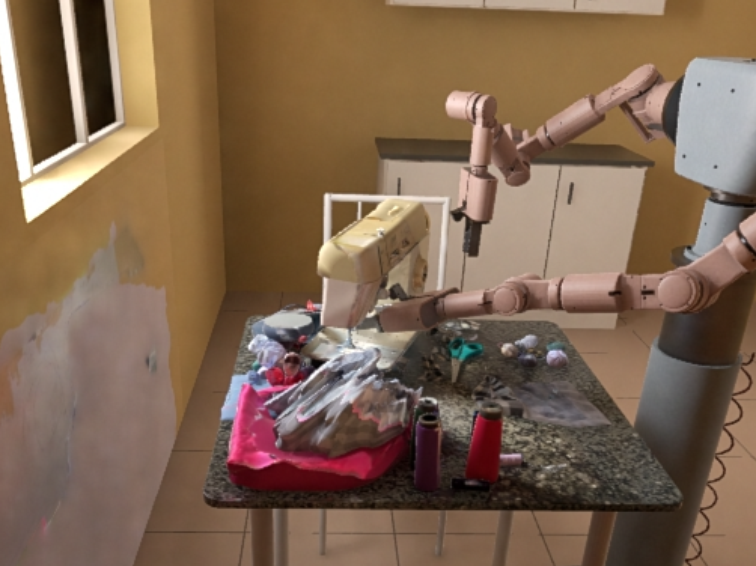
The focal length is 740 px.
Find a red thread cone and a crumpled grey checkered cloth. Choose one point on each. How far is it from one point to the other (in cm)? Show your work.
Red thread cone: at (484, 444), depth ≈ 110.6 cm
Crumpled grey checkered cloth: at (345, 416), depth ≈ 110.7 cm
Gap in the image plane ≈ 21.1 cm
Depth gap = 110.7 - 110.6 = 0.1 cm
Total distance = sqrt(gap in the image plane^2 + depth gap^2) = sqrt(21.1^2 + 0.1^2) = 21.1 cm
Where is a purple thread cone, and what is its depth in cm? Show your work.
Position in the image: (426, 443)
Edges: (427, 414), (427, 492)
Apparent size = 492 - 414 = 78 px
Real size ≈ 11.8 cm
Distance from the camera = focal length * real size / apparent size = 740 * 11.8 / 78 = 111.9 cm
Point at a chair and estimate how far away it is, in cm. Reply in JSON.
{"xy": [446, 217], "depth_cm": 212.5}
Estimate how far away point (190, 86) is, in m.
2.90
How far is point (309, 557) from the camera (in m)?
2.13
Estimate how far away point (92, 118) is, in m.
2.90
